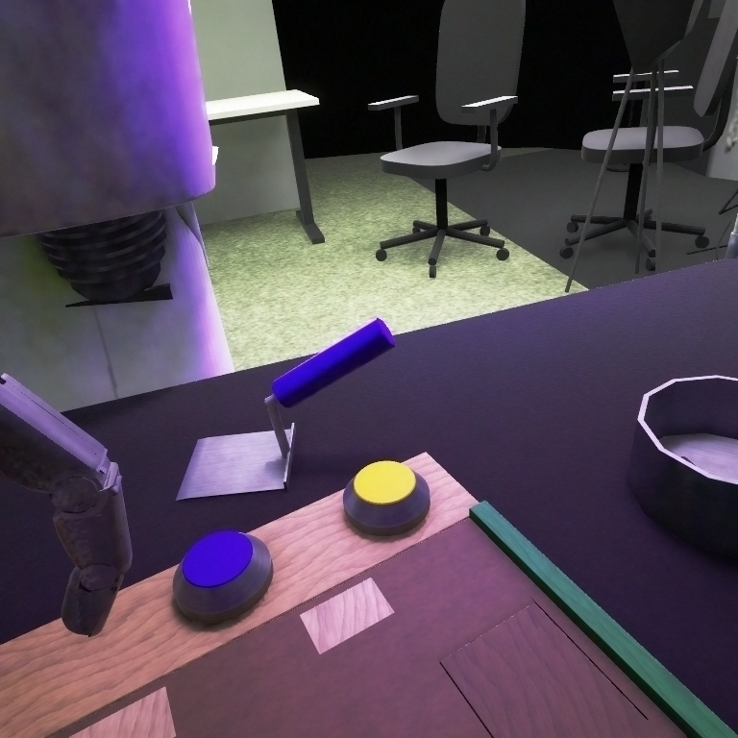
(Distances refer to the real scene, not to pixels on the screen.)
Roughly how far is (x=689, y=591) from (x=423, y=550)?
0.128 metres

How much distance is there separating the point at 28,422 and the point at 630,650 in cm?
21.3

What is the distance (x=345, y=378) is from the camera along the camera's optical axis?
0.460m

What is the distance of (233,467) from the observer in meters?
0.374

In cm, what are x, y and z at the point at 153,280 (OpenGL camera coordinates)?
(-21.7, 8.9, -56.2)

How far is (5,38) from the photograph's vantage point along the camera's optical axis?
0.962 feet

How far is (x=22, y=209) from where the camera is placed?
1.124 feet

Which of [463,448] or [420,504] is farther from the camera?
[463,448]

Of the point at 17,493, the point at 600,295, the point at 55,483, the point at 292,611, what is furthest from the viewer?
the point at 600,295

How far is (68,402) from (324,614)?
1.369ft

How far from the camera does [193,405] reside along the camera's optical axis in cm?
44.8

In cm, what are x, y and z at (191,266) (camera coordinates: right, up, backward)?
(-18.2, 10.5, -57.5)

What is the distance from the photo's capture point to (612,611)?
260mm

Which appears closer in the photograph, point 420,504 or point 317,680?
point 317,680

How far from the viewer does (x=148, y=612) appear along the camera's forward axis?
0.804 ft

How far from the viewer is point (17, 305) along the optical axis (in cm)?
53.6

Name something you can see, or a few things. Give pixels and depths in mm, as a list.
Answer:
- blue tejo [234,588]: 236 mm
- yellow-topped disc [389,484]: 275 mm
- trowel [225,470]: 372 mm

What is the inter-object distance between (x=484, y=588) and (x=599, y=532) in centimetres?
9.6
